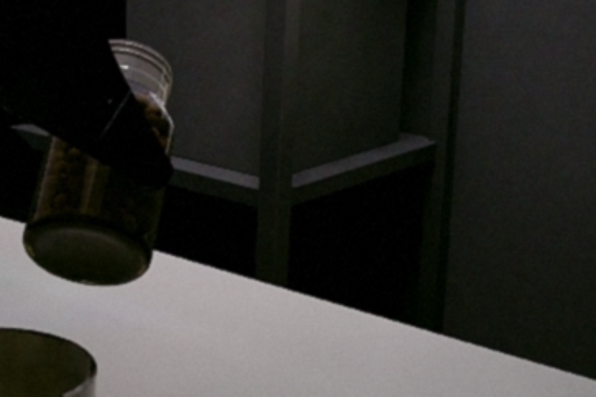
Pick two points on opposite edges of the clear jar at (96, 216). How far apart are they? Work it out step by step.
True size: about 4.7 cm
Edges: (31, 200), (157, 232)
Apparent size = sqrt((157 - 31)^2 + (232 - 200)^2) = 130 px
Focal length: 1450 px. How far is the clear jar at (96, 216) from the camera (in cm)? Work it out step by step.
Distance = focal length * true size / apparent size = 1450 * 4.7 / 130 = 52.4 cm
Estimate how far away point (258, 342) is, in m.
0.769
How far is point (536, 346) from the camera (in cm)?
206.0
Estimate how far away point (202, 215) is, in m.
2.221
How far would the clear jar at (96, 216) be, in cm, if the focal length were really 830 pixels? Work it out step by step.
Distance = focal length * true size / apparent size = 830 * 4.7 / 130 = 30.0 cm
